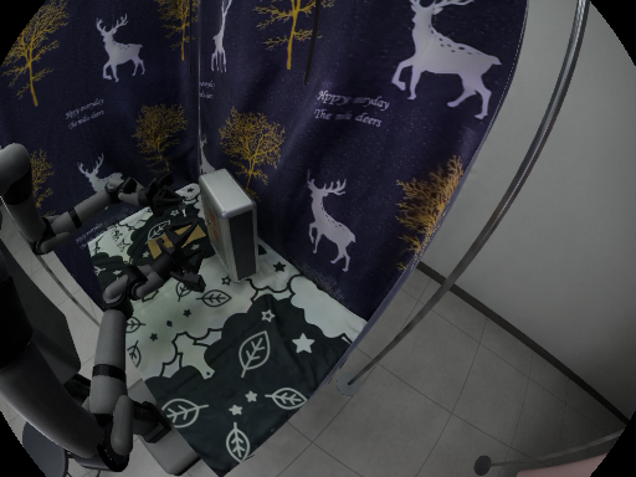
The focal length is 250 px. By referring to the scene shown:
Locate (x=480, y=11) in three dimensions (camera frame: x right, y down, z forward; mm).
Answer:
(258, -361, 215)

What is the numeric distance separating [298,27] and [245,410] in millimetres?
891

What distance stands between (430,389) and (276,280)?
1208 millimetres

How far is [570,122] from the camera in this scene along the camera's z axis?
717 millimetres

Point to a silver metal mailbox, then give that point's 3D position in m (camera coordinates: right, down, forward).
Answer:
(232, 209), at (-0.200, -0.069, 0.560)

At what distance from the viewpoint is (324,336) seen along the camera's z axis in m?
0.665

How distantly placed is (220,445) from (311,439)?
0.798m

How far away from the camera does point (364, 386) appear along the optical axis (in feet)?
3.971

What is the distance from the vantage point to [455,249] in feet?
5.292

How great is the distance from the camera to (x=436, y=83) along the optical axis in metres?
0.343

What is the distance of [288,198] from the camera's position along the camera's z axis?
25.19 inches

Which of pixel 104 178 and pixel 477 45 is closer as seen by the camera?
pixel 477 45

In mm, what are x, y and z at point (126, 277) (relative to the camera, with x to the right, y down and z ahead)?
(-373, 76, 380)

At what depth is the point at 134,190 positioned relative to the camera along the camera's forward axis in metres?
0.592

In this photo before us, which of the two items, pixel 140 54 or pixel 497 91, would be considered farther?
pixel 140 54

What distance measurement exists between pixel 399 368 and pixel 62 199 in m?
1.856

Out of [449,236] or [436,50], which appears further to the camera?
[449,236]

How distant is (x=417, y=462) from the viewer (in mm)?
879
